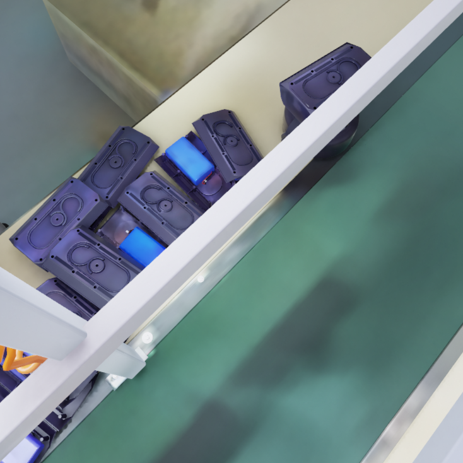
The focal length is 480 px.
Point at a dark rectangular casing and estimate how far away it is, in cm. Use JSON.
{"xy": [48, 227], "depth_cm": 92.1}
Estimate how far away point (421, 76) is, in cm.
113.8
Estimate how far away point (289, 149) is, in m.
0.576
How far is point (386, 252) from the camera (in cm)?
95.0
